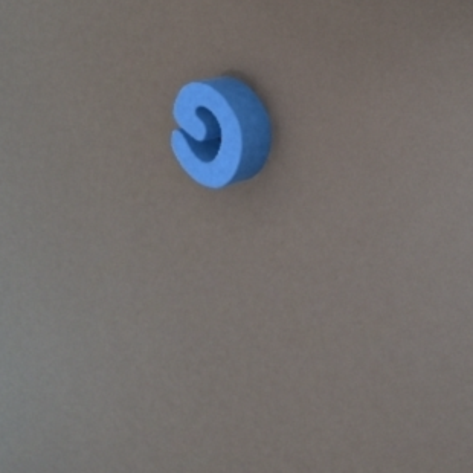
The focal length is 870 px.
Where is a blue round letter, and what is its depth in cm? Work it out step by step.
Location: (244, 118)
Endpoints: (211, 79), (229, 184)
Size in pixels = √((229 − 211)² + (184 − 79)²) = 107 px
Actual size ≈ 3.1 cm
Distance from the camera = focal length × actual size ÷ size in pixels = 870 × 3.1 ÷ 107 = 25.2 cm
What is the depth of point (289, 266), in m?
0.257
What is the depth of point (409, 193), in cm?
22.1
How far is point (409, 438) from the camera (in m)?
0.236
